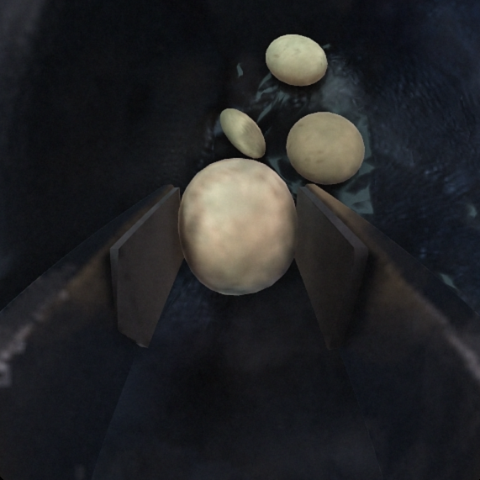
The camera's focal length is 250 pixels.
Side to side, the width of the pale beige potato near [234, 215] is about 41 millimetres.
Out of the pale beige potato near [234, 215] and the potato near [297, 55], closest to the camera is the pale beige potato.
